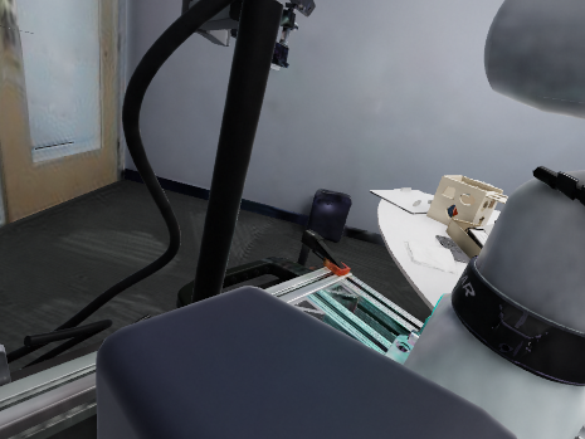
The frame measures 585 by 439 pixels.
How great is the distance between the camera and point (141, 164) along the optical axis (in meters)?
0.269

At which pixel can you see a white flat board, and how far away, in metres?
(389, 196), 1.151 metres

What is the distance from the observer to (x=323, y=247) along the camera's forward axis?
1.722ft

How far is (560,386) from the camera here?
0.224 meters

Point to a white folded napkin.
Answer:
(427, 258)

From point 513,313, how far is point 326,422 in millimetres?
189

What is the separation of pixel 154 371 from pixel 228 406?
40 mm

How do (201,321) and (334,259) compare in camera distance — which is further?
(334,259)

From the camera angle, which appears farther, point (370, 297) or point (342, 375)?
point (370, 297)

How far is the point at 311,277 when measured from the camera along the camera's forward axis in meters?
0.482

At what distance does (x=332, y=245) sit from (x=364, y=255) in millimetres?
252

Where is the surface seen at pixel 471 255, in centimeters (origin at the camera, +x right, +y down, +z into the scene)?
(44.4, 9.2, 78.9)

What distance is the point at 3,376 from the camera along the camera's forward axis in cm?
24.6

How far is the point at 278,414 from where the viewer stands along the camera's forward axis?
121 mm

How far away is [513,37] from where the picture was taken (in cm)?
23.7

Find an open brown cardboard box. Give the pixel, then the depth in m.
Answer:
(452, 229), 0.914 m

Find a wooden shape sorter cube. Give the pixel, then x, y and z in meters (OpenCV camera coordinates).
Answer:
(457,185), at (0.504, -0.103, 0.972)

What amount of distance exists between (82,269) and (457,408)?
187.1 cm

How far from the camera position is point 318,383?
0.139 m

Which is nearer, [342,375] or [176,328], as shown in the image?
[342,375]

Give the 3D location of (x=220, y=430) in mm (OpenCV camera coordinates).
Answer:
(-26, 75, 113)
